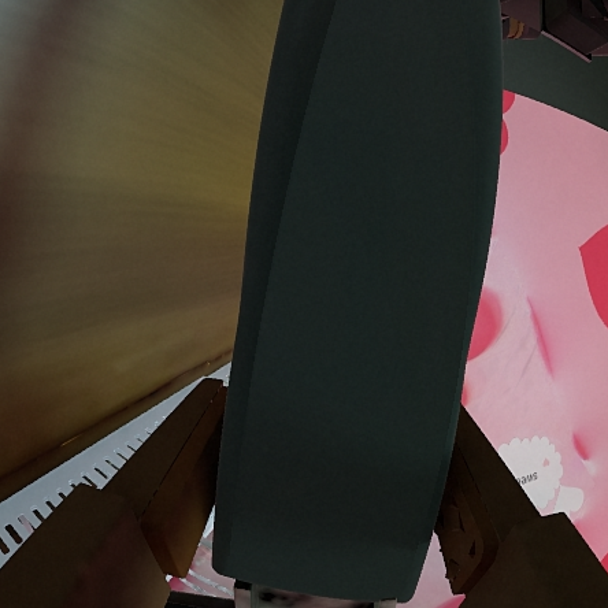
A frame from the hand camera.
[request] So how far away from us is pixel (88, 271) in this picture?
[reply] 14.9 centimeters
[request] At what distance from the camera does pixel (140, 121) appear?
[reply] 14.5 centimeters
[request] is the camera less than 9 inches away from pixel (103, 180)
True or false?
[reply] true
